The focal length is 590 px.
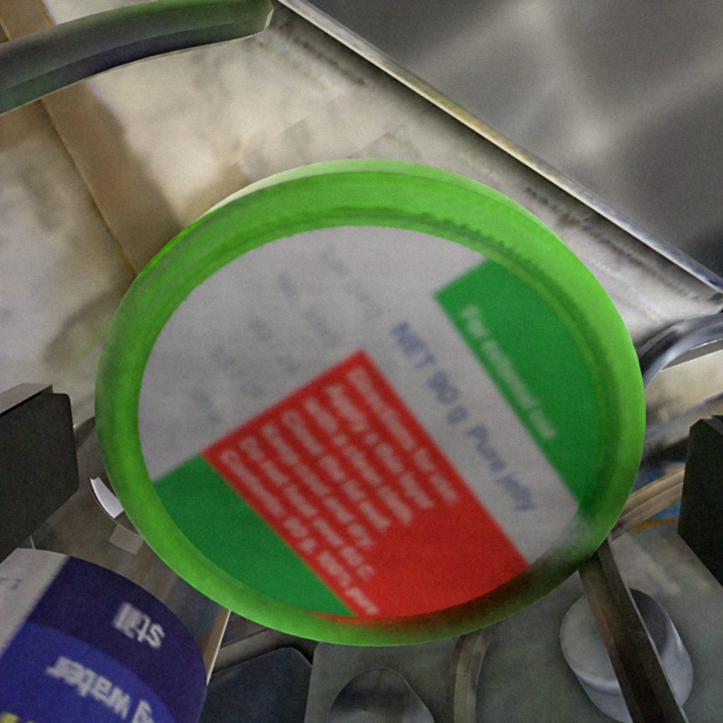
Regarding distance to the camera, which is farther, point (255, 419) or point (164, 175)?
point (164, 175)

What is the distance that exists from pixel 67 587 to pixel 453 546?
0.192ft

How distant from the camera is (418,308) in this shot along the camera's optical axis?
6.8 centimetres

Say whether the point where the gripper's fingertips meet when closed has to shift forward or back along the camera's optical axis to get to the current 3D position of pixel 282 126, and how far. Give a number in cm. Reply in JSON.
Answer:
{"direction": "forward", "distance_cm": 2.9}

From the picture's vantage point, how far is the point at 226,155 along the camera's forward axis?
0.109 m

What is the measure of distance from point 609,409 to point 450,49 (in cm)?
5.7

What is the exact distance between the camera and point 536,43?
3.41 inches

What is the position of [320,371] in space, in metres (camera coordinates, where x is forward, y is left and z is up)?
(0.072, 0.005, -0.001)

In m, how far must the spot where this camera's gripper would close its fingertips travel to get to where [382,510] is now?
0.009

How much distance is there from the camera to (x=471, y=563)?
84 mm

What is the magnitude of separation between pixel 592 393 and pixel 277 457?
4.1 cm

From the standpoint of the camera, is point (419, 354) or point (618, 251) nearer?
point (419, 354)

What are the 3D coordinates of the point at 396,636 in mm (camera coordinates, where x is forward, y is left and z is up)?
(89, -5, -42)

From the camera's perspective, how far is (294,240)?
0.065 metres

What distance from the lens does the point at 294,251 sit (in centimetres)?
6.6

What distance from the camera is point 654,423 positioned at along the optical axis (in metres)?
0.128

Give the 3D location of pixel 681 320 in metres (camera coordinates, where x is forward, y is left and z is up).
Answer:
(0.118, -0.064, 0.008)

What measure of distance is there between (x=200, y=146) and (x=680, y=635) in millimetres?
125

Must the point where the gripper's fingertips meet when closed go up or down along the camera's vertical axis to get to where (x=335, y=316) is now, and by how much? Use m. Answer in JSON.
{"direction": "up", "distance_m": 0.018}

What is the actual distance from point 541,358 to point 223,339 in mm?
38

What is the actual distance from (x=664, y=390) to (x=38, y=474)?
117mm

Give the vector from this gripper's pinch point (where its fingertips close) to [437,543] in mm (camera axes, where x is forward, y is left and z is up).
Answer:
(5, -9, -13)

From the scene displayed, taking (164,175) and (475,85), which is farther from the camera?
(164,175)

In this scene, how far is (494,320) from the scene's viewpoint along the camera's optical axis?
0.068 m

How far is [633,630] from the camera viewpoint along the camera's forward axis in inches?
2.78
